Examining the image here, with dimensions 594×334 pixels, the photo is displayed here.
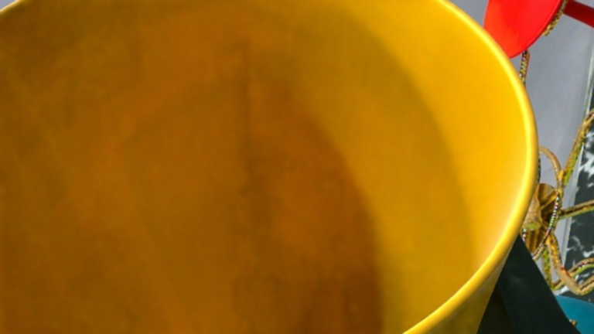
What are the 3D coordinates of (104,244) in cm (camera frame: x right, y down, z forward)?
(-4.0, 1.6, 14.7)

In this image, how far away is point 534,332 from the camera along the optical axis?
0.101 m

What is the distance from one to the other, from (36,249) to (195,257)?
0.137 feet

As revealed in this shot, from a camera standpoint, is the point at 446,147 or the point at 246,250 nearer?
the point at 446,147

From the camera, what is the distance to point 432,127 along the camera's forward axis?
0.397 ft

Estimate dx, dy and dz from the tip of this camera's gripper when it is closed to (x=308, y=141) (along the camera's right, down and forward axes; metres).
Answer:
(0.013, -0.022, 0.013)

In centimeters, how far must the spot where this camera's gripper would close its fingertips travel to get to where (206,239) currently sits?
3.0

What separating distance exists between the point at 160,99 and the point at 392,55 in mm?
47

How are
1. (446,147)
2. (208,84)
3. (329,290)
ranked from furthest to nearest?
(329,290) → (208,84) → (446,147)

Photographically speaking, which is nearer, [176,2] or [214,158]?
[176,2]

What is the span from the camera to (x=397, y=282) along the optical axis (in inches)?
5.79

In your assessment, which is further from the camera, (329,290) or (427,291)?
(329,290)

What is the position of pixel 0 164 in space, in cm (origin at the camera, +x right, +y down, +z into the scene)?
(-4.8, 0.0, 11.5)

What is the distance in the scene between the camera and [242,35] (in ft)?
0.432

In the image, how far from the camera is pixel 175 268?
0.528 ft

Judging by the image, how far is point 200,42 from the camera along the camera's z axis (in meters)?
0.132

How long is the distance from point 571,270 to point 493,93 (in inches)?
11.76

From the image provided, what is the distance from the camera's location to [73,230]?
5.44 inches

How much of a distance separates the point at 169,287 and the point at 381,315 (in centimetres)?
4.8

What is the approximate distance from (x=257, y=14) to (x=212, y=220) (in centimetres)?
5.3

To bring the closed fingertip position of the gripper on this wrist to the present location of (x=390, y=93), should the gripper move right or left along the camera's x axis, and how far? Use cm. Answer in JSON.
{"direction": "right", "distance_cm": 2.7}

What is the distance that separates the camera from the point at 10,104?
0.115m

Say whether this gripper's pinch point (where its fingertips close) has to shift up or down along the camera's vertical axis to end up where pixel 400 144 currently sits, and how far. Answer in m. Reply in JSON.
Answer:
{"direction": "up", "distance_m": 0.021}

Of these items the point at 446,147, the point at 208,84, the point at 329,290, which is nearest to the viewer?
the point at 446,147

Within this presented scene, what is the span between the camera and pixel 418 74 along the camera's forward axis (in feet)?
0.389

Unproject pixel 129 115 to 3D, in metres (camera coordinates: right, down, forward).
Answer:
(-0.032, -0.010, 0.137)
